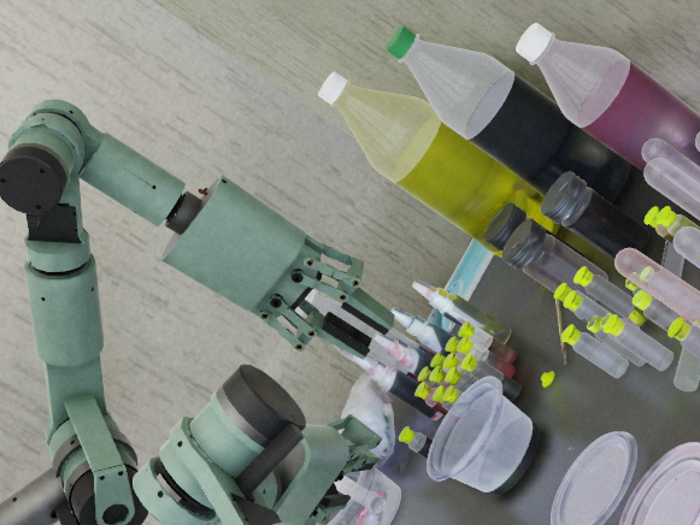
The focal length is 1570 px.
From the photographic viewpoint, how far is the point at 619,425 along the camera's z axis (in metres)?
1.243

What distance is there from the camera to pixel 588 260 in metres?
1.495

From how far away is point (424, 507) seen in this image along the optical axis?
4.914 feet

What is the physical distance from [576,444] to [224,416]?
428mm

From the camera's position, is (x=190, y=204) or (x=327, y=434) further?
(x=190, y=204)

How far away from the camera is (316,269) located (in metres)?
1.413

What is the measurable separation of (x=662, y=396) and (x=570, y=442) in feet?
0.393

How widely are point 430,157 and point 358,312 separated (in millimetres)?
206

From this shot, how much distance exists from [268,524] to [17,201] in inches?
18.86

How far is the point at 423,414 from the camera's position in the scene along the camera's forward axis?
64.78 inches

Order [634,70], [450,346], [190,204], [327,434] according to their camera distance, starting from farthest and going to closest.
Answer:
[450,346], [190,204], [634,70], [327,434]

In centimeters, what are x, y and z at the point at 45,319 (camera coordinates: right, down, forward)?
(-27.1, 5.1, 141.1)

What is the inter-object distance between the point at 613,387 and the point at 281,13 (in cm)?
63.8

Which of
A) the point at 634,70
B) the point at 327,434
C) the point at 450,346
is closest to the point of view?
the point at 327,434

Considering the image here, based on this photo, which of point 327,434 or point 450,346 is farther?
point 450,346

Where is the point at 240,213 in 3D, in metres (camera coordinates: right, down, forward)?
(-0.096, -0.043, 1.386)

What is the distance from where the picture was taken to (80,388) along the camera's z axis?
4.852ft

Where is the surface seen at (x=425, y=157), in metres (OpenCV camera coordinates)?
(0.075, -0.104, 1.560)

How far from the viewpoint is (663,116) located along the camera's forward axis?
1.309 m

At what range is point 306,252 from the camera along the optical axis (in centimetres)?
140.8

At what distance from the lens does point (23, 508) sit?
4.758ft

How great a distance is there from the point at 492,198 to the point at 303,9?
298mm

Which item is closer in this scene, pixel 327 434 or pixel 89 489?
pixel 327 434
